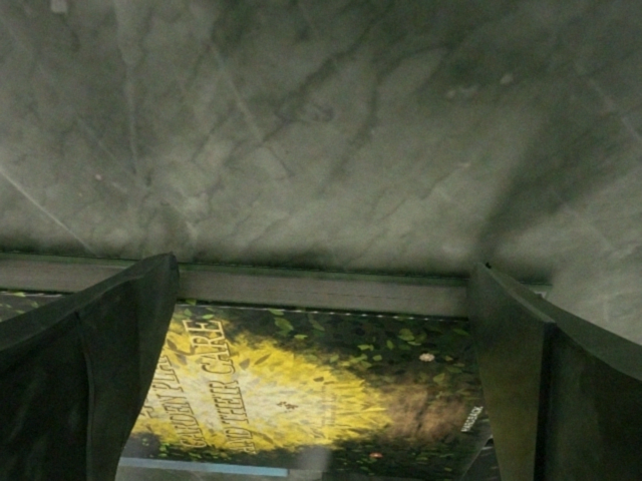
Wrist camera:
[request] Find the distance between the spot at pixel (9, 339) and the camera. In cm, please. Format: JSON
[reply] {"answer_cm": 8.5}
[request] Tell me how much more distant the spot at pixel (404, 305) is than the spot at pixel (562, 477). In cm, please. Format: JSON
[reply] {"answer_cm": 6.0}
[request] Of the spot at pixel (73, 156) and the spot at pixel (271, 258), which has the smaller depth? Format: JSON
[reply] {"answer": "spot at pixel (73, 156)"}
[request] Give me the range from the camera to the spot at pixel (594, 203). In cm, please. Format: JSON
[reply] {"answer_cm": 13.5}
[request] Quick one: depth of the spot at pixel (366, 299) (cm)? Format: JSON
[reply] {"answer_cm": 15.9}
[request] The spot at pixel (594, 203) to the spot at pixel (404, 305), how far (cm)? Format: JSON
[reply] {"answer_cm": 6.0}
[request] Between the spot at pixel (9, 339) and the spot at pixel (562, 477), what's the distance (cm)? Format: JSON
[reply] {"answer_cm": 10.4}
